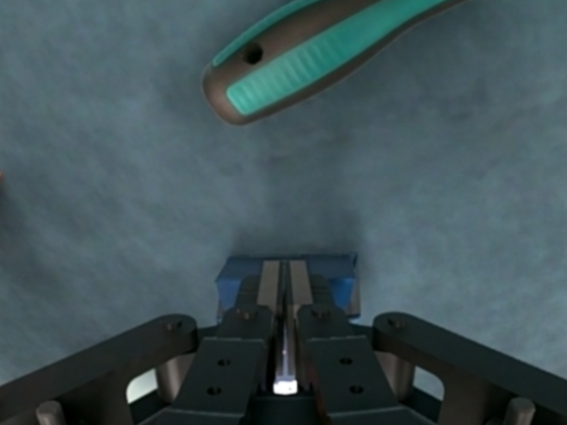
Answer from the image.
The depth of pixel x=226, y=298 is 6.3 inches.
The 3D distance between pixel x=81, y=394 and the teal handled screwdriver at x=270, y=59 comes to 3.5 inches.
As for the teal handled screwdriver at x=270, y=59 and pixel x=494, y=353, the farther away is the teal handled screwdriver at x=270, y=59.
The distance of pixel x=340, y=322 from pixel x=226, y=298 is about 2.5 inches.
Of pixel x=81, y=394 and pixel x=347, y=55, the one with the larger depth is pixel x=347, y=55.
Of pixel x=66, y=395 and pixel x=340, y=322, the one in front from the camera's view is pixel x=66, y=395.
